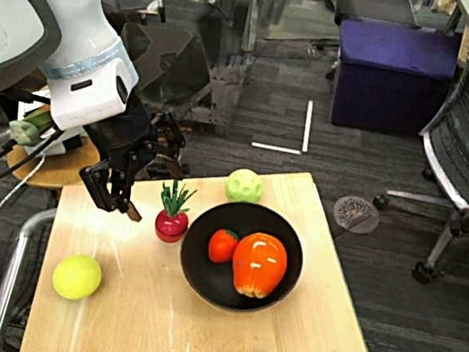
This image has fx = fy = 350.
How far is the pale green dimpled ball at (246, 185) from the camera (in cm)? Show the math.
True size ~ 6.3 cm
Edges: (225, 185), (263, 186)
Size in pixels = sqrt((263 - 225)**2 + (186 - 185)**2) = 38 px
Depth = focal length * true size / size in pixels = 350 * 6.3 / 38 = 58.0 cm
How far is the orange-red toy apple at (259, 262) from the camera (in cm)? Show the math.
True size ~ 8.9 cm
Edges: (259, 233), (259, 298)
Size in pixels = 298 - 233 = 65 px
Depth = focal length * true size / size in pixels = 350 * 8.9 / 65 = 47.9 cm
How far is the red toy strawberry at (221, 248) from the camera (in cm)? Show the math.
True size ~ 5.2 cm
Edges: (215, 262), (229, 230)
Size in pixels = sqrt((229 - 215)**2 + (262 - 230)**2) = 35 px
Depth = focal length * true size / size in pixels = 350 * 5.2 / 35 = 52.0 cm
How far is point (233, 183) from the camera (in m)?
0.58
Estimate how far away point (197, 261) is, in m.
0.53
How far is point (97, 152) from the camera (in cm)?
81.4
